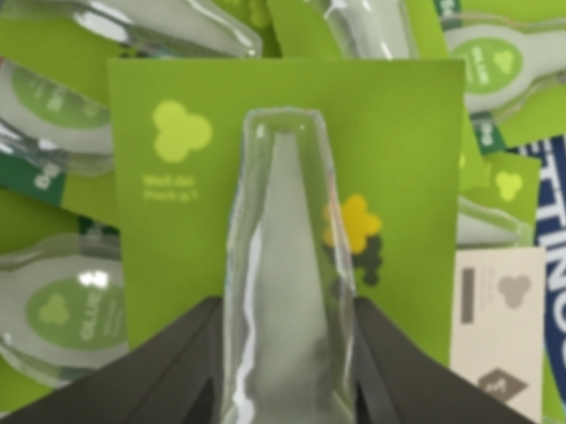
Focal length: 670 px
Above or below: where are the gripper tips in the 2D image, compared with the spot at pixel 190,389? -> Above
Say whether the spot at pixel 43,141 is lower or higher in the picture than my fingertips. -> Higher
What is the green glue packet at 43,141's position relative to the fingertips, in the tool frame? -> Left 7.0 cm; up 1.0 cm; forward 6.7 cm
